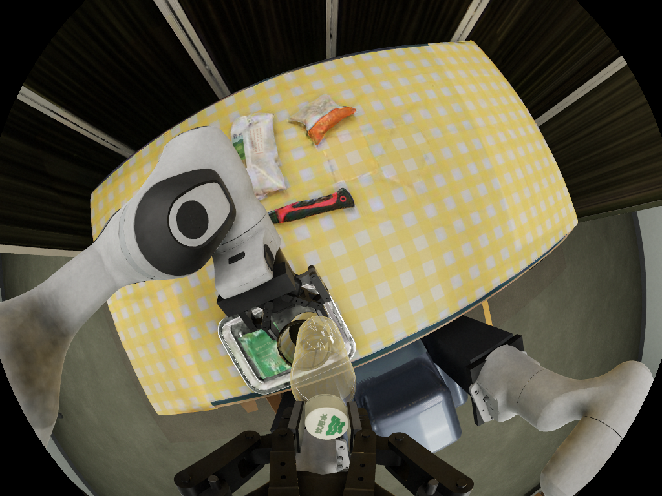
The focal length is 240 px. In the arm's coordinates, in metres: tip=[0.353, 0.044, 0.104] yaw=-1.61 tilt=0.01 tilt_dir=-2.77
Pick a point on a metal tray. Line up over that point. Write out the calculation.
Metal tray: pixel (232, 343)
Spot straight below the gripper: (326, 379)
Error right in the picture ≈ -0.200 m
Error up in the picture ≈ -0.061 m (measured in the arm's xy plane; from this camera angle, the point appears above the landing spot)
Picture right, in the arm's axes = (cos(yaw), sin(yaw)) = (cos(-1.61), sin(-1.61)) = (-0.039, -0.999)
Picture up, in the arm's axes = (-sin(yaw), cos(yaw)) = (0.999, -0.039)
Move = error right × picture right + error up × picture up = -0.200 × (-0.039, -0.999) + (-0.061) × (0.999, -0.039) = (-0.053, 0.202) m
New position = tip + move = (0.353, 0.044) + (-0.053, 0.202) = (0.300, 0.246) m
Length of the move = √((-0.053)² + 0.202²) = 0.209 m
Already lined up (within 0.02 m)? 0.209 ≥ 0.02, so no
